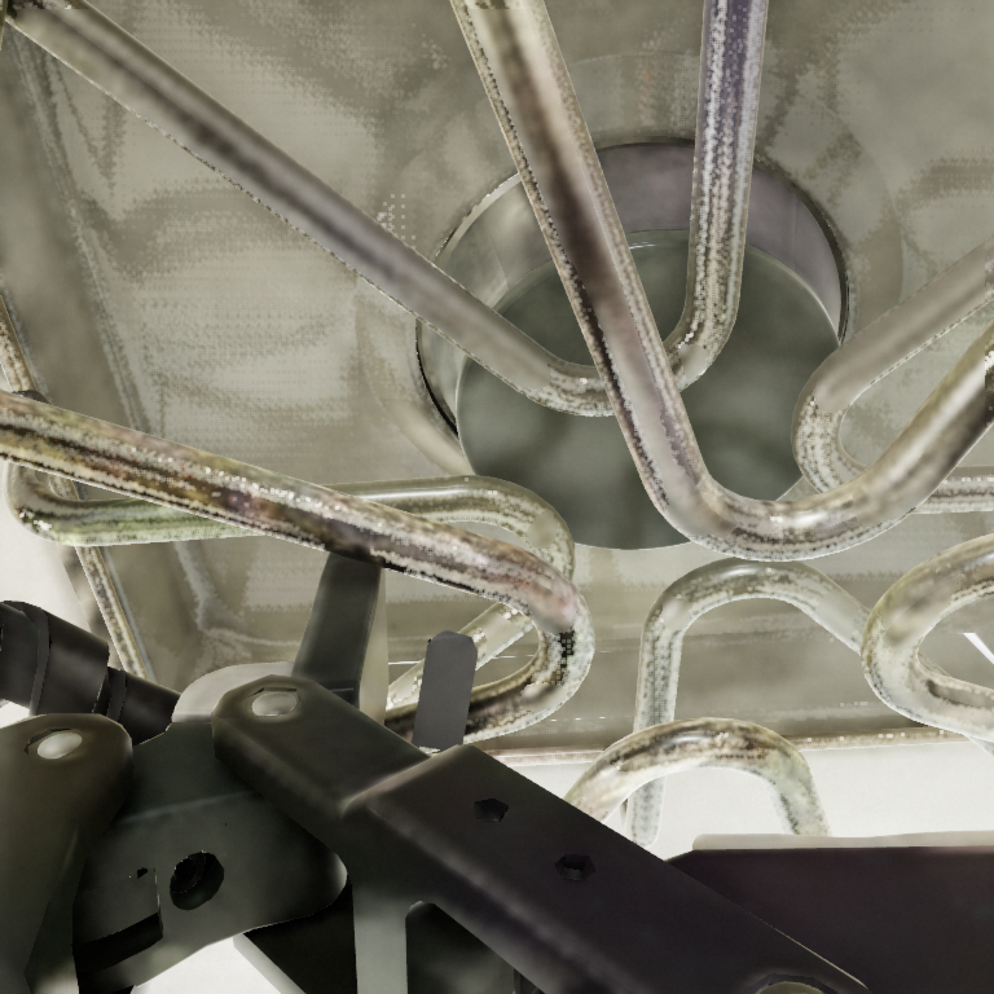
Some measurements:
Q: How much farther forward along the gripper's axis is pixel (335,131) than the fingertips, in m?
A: It's 0.051 m.
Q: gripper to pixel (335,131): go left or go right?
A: Left, I think.
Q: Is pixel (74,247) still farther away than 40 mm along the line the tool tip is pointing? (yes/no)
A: yes
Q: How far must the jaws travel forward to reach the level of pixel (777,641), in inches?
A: About 3.7 in along the axis.
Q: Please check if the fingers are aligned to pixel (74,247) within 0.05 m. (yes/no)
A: no
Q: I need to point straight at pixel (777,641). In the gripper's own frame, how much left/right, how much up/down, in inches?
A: The gripper should go 1.7 in to the right and 2.4 in down.
